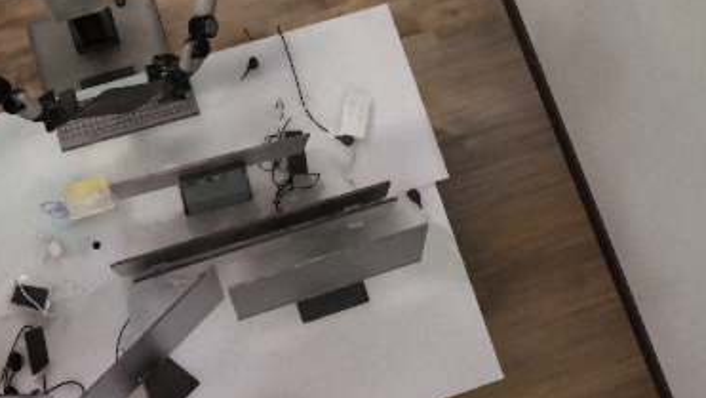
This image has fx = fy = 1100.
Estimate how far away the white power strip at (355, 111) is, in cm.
348.3
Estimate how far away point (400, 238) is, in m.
2.956
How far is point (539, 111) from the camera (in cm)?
432.5
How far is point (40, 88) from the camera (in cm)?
416.9
